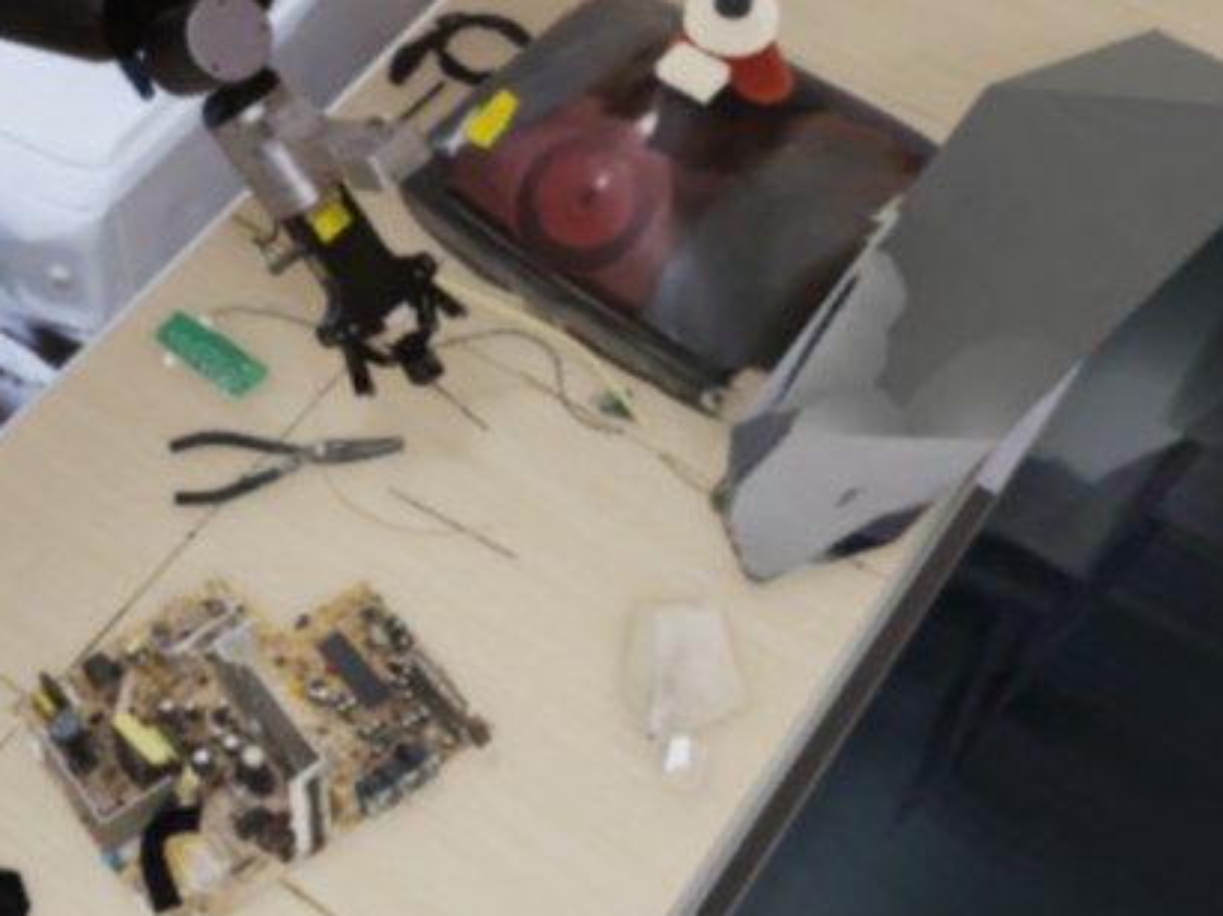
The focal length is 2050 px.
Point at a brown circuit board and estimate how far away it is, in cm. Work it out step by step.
Position in the image: (252, 693)
Endpoints: (83, 827), (407, 623)
Apparent size = sqrt((407 - 83)^2 + (827 - 623)^2) = 383 px
Real size ≈ 25.5 cm
Distance = focal length * real size / apparent size = 2050 * 25.5 / 383 = 136.5 cm
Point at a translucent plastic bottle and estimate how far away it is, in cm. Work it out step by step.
Position in the image: (672, 690)
Endpoints: (626, 687), (742, 687)
Apparent size = 742 - 626 = 116 px
Real size ≈ 7.8 cm
Distance = focal length * real size / apparent size = 2050 * 7.8 / 116 = 137.8 cm
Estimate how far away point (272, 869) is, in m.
1.29
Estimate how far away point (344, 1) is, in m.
2.02
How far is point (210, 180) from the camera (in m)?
1.94
